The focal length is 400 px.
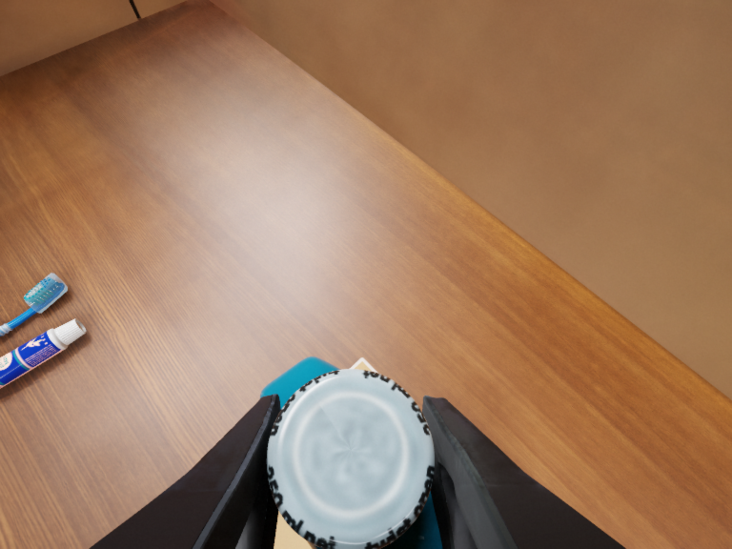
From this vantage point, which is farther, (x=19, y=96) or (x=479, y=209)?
(x=19, y=96)

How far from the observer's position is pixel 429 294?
396 mm

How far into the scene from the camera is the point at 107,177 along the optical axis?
1.517ft

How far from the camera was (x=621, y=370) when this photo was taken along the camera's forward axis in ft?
1.186

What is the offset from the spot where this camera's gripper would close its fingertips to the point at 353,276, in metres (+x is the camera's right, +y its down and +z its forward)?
(-0.010, -0.033, 0.304)

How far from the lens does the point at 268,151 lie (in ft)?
1.600

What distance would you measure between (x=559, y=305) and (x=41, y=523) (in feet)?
1.536

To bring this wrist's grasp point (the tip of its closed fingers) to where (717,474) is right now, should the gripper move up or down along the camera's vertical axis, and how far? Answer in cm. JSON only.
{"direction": "down", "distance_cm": 12.5}

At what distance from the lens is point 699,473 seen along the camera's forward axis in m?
0.321

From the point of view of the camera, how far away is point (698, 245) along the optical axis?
0.965ft

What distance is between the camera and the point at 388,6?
1.257ft

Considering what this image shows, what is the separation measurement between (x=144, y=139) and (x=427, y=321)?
1.347 feet

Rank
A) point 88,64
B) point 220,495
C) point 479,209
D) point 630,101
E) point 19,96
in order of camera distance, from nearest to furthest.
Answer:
point 220,495
point 630,101
point 479,209
point 19,96
point 88,64

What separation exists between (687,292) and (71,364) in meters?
0.527

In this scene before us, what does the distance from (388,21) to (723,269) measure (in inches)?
14.10

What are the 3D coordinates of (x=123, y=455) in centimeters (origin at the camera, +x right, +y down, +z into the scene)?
(-19.5, 14.5, 32.0)

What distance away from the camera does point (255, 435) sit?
74 mm

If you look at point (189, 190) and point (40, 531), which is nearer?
point (40, 531)

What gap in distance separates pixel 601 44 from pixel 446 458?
30.0 cm

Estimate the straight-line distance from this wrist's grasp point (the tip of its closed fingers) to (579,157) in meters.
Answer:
0.315

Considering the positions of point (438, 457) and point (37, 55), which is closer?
point (438, 457)

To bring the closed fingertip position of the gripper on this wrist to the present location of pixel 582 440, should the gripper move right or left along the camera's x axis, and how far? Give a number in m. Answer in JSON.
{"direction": "right", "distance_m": 0.183}

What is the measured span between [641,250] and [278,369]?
32.6 cm

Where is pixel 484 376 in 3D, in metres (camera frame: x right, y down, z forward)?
(0.106, 0.091, 0.357)

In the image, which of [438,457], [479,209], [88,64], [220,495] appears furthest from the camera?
[88,64]

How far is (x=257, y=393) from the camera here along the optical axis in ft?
1.135

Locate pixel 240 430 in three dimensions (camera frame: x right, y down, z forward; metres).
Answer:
(-0.024, 0.030, 0.076)
